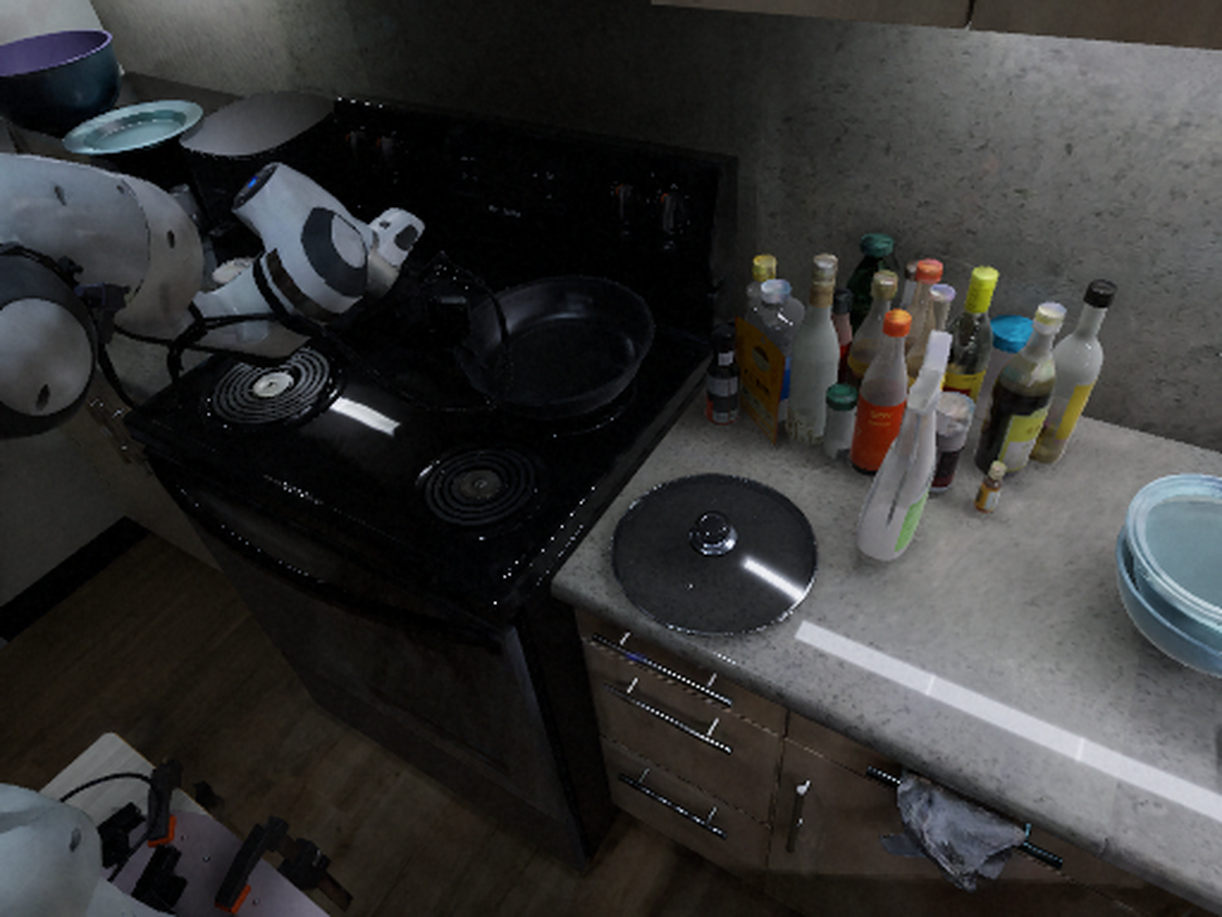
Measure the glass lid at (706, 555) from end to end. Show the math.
True size ≈ 26.2 cm
Edge pixels: (611, 555), (818, 555)
Apparent size = 818 − 611 = 207 px
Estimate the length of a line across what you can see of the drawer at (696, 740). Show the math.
True size ≈ 31.4 cm
Edge pixels: (592, 694), (780, 778)
Apparent size = √((780 − 592)² + (778 − 694)²) = 206 px
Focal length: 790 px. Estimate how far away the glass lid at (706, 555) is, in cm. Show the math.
Distance from the camera = focal length × true size / apparent size = 790 × 26.2 / 207 = 100.0 cm
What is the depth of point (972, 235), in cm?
107.4
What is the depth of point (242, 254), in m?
1.54
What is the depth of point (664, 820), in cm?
145.7
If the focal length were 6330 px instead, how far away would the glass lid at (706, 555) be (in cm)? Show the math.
Distance from the camera = focal length × true size / apparent size = 6330 × 26.2 / 207 = 801.2 cm
